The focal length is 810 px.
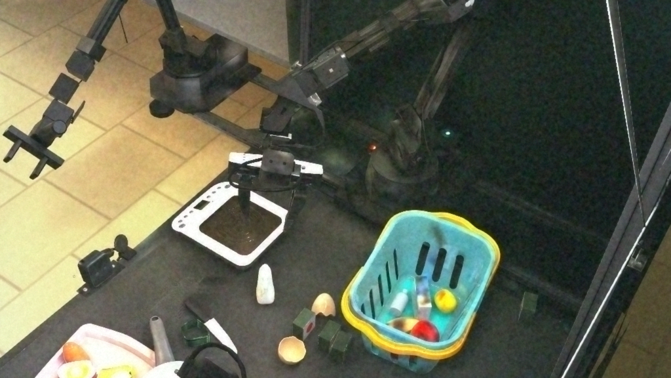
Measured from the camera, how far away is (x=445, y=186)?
60.03 inches

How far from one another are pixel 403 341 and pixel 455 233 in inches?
9.35

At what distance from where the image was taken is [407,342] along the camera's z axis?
116.8 cm

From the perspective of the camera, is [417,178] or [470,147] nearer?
[417,178]

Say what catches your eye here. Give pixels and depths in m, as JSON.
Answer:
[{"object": "toy paring knife", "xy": [210, 322], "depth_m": 1.310}, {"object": "light blue basket", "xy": [479, 272], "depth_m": 1.319}, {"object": "green sushi slice", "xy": [528, 299], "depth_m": 1.341}, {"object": "yellow toy food", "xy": [441, 299], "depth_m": 1.338}]

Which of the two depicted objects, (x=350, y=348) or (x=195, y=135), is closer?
(x=350, y=348)

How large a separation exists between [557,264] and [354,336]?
0.408 m

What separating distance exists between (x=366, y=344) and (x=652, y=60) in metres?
0.619

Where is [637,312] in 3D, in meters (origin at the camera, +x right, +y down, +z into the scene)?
(0.878, 0.359, 2.347)

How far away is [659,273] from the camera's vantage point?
2460 mm

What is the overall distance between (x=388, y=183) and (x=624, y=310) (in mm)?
551

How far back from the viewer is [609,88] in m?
1.297

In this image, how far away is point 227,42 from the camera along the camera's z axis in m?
1.770

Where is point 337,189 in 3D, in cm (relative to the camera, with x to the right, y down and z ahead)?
(0.4, 0.2, 155.0)

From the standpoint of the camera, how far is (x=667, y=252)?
2522 mm

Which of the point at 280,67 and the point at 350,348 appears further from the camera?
the point at 280,67

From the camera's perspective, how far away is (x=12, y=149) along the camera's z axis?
1280mm

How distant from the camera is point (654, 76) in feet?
4.082
